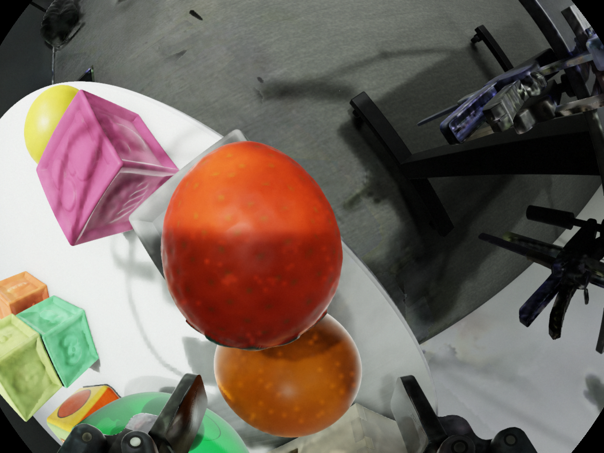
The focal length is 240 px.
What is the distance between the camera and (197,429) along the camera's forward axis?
70mm

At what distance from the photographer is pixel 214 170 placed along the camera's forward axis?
4.1 cm

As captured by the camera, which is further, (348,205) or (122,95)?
(348,205)

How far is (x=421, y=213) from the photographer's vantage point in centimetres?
87.9

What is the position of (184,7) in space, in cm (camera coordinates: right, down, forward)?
(-55.6, -103.3, 71.5)

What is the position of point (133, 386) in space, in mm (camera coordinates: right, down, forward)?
(-157, 149, 153)

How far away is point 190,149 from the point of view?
12.3 cm

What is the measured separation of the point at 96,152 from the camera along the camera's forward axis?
0.07 metres

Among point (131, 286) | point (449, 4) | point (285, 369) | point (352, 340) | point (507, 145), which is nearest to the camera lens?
point (285, 369)

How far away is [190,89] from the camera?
79.0 cm

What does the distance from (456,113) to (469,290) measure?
111.3cm

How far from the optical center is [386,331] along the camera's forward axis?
141mm

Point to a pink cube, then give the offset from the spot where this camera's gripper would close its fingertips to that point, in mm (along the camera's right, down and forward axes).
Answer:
(79, 170), offset (-97, -95, -25)

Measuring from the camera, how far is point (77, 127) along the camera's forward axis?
0.07 metres

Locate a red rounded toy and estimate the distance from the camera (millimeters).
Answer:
(252, 225), 38 millimeters

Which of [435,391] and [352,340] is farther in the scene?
[435,391]

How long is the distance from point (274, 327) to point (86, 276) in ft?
0.63

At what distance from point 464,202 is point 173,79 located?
133.0cm

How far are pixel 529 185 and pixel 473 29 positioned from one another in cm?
88.4
